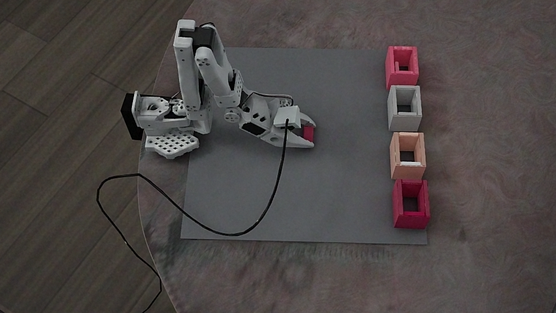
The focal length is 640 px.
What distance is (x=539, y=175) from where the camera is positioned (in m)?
1.062

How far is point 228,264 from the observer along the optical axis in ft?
3.256

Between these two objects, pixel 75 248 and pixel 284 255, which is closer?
pixel 284 255

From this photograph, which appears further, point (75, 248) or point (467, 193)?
point (75, 248)

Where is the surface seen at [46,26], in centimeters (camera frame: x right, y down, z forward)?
(-79.3, -44.3, 220.3)

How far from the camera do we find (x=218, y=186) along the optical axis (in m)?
1.053

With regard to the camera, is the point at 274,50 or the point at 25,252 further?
the point at 25,252

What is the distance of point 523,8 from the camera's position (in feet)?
4.062

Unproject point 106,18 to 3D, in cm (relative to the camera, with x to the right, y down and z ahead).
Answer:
(-59.3, -47.7, 221.9)

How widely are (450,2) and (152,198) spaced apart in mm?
681

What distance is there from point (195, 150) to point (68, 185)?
3.127ft

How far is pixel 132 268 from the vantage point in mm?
1776

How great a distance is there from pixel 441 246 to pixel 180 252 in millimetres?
406

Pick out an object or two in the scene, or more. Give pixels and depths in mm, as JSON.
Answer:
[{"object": "pink box", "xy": [394, 77], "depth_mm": 1110}, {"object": "peach box", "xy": [412, 170], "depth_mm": 1027}, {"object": "dark magenta box", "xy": [408, 217], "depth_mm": 975}, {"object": "white box", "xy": [401, 97], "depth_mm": 1107}]

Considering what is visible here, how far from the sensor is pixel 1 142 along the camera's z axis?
77.91 inches

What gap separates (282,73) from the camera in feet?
3.819

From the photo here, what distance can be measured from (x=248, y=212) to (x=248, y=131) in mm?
129

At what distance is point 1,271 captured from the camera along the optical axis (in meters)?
1.776
